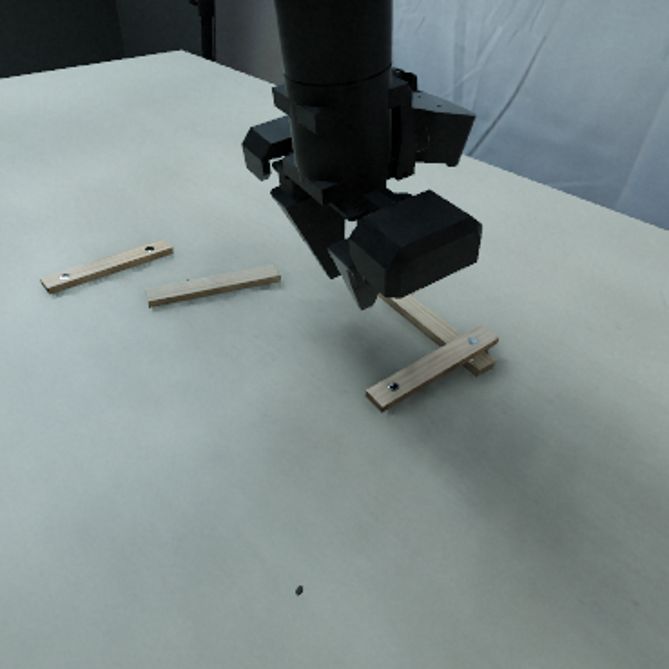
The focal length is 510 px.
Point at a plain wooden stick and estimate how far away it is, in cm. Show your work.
Pixel: (218, 283)
Edge pixels: (147, 298), (279, 271)
Size in the image = √((279 − 147)² + (298 − 271)²) = 135 px
True size ≈ 11.0 cm
Depth = focal length × true size ÷ size in the image = 510 × 11.0 ÷ 135 = 41.6 cm
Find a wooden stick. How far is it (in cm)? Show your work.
Pixel: (131, 256)
Edge pixels: (43, 286), (169, 244)
Size in the image = √((169 − 43)² + (286 − 244)²) = 133 px
True size ≈ 10.9 cm
Depth = focal length × true size ÷ size in the image = 510 × 10.9 ÷ 133 = 41.8 cm
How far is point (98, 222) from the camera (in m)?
0.491
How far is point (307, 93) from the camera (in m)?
0.252
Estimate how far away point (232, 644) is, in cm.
22.7
